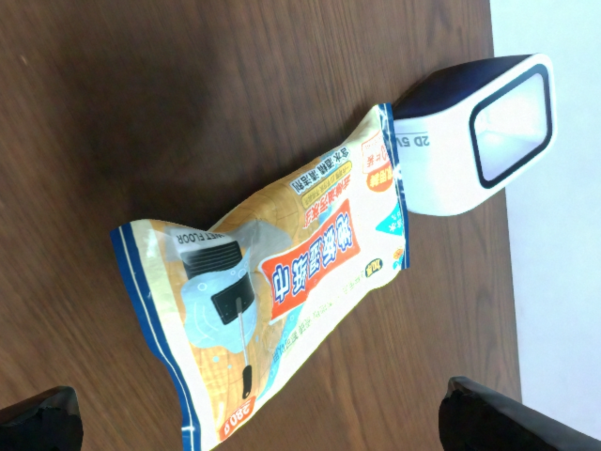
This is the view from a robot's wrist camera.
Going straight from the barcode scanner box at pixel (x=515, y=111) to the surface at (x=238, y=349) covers 29.5 centimetres.
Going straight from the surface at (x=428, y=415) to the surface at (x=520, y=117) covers 32.2 centimetres.
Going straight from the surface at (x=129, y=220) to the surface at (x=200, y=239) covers 4.6 centimetres.
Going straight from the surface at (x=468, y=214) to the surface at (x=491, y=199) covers 6.1 centimetres.
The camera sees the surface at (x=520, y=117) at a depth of 36.8 centimetres.
